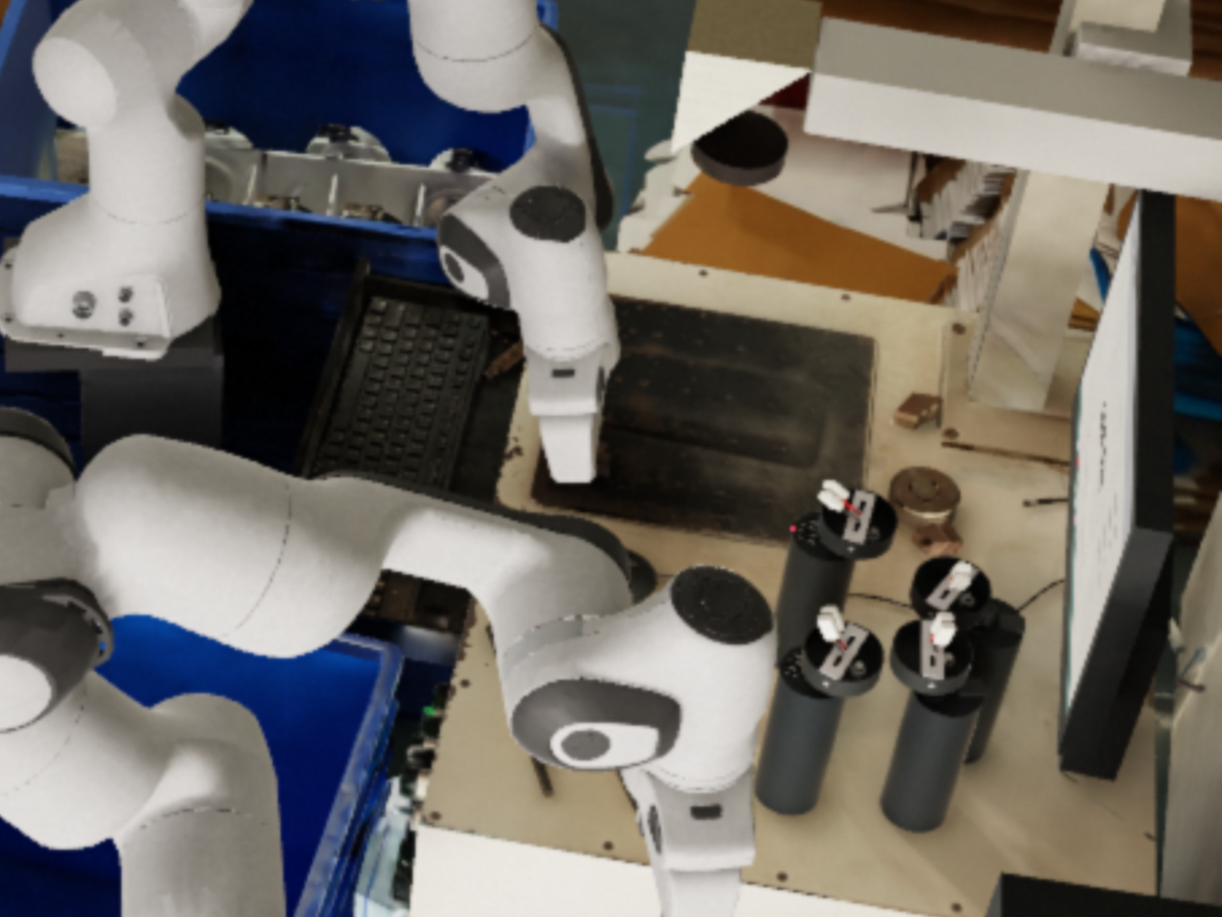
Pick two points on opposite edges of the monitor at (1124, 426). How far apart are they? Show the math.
Real size ≈ 51.1 cm
Endpoints: (1109, 779), (1134, 202)
Size in pixels = √((1134 - 1109)² + (779 - 202)²) = 578 px
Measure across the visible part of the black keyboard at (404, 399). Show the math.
Real size ≈ 12.6 cm
Endpoints: (345, 383), (463, 415)
Size in pixels = √((463 - 345)² + (415 - 383)²) = 122 px
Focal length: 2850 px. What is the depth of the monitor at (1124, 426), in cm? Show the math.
Depth = focal length · real size / size in pixels = 2850 · 51.1 / 578 = 252.0 cm
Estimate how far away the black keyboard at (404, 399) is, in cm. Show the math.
Depth = focal length · real size / size in pixels = 2850 · 12.6 / 122 = 294.3 cm
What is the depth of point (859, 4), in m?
3.952
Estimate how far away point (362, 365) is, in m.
2.919
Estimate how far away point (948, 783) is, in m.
2.439
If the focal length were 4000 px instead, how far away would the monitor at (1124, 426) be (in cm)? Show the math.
Depth = focal length · real size / size in pixels = 4000 · 51.1 / 578 = 353.6 cm
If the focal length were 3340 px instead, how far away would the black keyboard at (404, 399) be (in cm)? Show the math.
Depth = focal length · real size / size in pixels = 3340 · 12.6 / 122 = 345.0 cm
